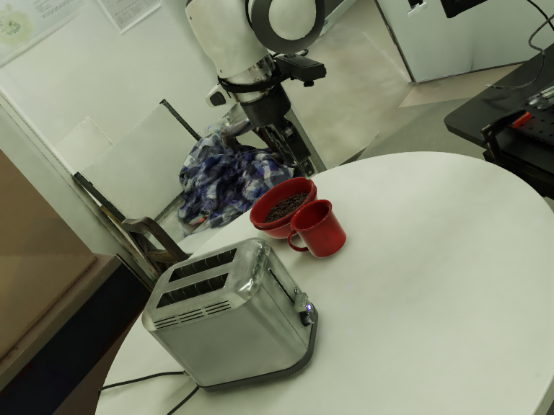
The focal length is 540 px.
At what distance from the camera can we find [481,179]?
39.92 inches

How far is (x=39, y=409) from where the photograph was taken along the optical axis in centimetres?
142.7

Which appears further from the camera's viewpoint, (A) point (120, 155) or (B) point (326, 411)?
(A) point (120, 155)

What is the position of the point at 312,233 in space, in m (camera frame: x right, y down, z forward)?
(0.068, 0.049, 1.038)

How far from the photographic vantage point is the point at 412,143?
277.2 centimetres

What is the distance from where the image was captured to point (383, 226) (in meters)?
1.057

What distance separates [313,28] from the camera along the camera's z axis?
28.67 inches

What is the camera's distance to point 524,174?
1013 millimetres

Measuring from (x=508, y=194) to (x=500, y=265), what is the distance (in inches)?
6.71

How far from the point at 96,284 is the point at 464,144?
1768 millimetres

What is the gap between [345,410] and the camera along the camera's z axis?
76.7cm

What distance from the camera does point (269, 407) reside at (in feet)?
2.773

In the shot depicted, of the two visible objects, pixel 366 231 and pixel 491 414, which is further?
pixel 366 231

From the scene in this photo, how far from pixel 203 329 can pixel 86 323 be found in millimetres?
818

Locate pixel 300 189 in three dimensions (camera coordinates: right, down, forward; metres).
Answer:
(0.054, -0.041, 1.258)

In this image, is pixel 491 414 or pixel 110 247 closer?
pixel 491 414

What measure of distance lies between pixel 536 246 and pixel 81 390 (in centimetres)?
124.3
